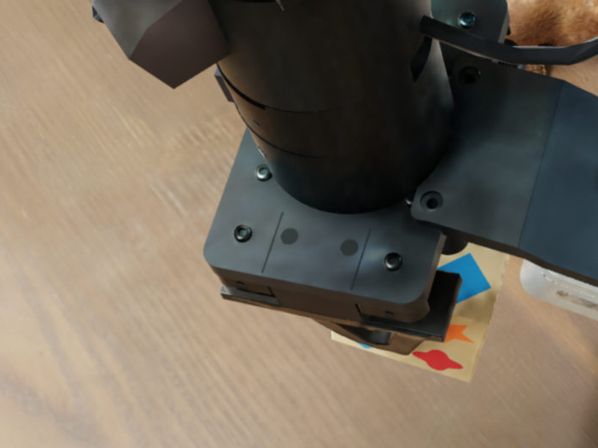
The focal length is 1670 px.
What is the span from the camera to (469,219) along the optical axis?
449 mm

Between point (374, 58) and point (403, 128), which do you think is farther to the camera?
point (403, 128)

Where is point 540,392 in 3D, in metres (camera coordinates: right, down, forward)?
(0.100, 0.070, 0.693)

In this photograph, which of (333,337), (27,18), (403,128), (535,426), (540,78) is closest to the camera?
(403,128)

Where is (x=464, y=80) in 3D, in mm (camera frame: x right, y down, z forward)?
(46, -40, 472)

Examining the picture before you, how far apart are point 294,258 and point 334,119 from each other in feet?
0.185

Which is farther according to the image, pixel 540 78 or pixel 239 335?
pixel 239 335

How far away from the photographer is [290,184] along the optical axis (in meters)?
0.459

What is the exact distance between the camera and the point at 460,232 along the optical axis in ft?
1.475

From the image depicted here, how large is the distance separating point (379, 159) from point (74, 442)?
30.3 cm

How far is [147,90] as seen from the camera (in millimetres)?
797

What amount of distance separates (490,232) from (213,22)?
0.105m

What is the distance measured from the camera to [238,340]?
717mm

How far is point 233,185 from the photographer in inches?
18.65

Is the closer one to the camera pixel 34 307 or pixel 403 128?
pixel 403 128

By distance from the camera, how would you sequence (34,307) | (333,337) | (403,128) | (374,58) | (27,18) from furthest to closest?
(27,18) > (34,307) > (333,337) > (403,128) > (374,58)

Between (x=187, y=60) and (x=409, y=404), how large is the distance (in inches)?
13.04

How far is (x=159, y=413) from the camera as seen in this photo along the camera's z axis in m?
0.701

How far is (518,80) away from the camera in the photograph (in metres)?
0.465

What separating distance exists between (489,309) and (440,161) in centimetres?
7.5

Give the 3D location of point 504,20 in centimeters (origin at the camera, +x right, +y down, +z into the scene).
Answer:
(5.9, -5.8, 48.0)

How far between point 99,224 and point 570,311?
0.213 metres

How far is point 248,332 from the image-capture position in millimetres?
719
